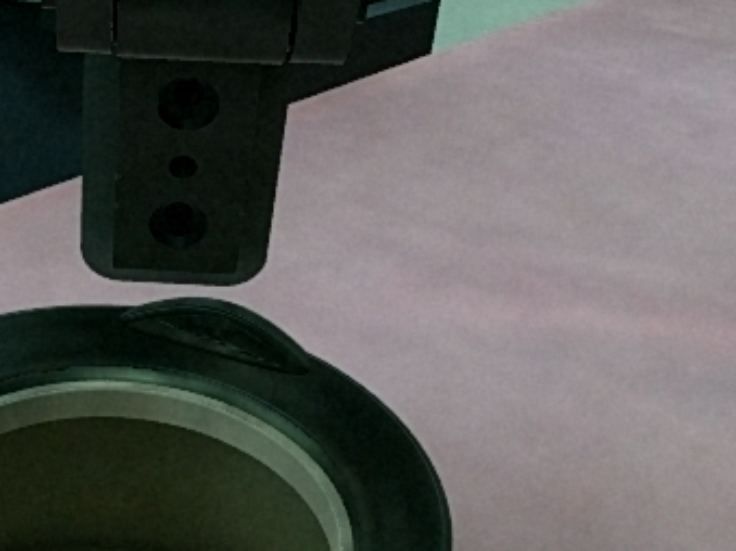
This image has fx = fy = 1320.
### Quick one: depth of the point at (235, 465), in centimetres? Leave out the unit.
21.0

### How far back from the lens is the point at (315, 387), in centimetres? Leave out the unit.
18.7

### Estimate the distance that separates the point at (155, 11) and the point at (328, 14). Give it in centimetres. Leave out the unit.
1.4

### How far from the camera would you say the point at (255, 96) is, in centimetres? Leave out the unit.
13.3

